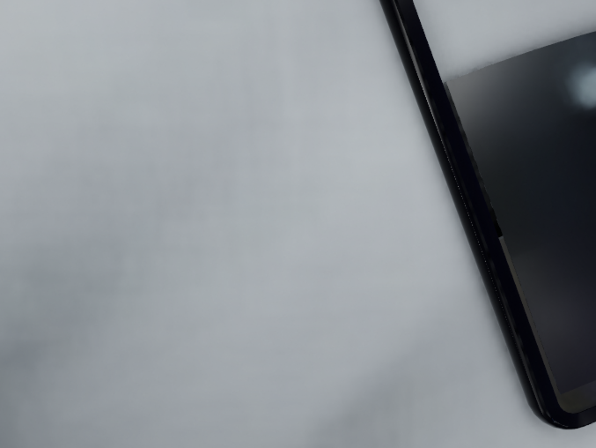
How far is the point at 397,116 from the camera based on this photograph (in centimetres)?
19.0

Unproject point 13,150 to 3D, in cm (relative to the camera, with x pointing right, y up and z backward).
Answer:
(-6.7, 1.7, -18.5)

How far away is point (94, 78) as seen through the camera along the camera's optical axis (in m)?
0.18

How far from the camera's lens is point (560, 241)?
0.19m

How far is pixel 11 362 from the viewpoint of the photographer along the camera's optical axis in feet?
0.63

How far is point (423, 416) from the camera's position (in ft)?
0.66

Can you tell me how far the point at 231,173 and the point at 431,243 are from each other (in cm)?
5.3

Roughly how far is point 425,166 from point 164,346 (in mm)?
79

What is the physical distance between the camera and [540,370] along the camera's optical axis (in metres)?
0.19

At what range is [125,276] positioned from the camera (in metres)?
0.19

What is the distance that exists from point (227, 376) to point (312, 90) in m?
0.07

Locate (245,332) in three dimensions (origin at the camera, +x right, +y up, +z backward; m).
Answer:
(-0.013, -0.027, -0.195)

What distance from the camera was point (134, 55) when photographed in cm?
18.4

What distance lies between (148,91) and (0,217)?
0.05m
